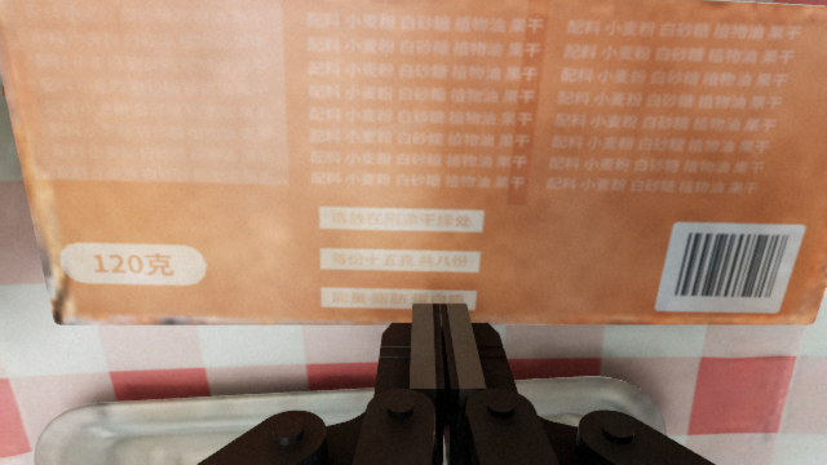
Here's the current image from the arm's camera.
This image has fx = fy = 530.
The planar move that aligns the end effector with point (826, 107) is 97 millimetres to the right and 56 millimetres up.
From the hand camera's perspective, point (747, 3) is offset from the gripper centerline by 80 millimetres up.
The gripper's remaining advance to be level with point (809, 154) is 23 millimetres.
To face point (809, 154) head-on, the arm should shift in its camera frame up.
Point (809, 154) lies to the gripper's right.
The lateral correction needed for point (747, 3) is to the right.
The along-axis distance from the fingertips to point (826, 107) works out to 23 millimetres.
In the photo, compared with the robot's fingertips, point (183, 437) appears lower.
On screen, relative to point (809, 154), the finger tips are lower.
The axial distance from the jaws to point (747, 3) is 24 millimetres.
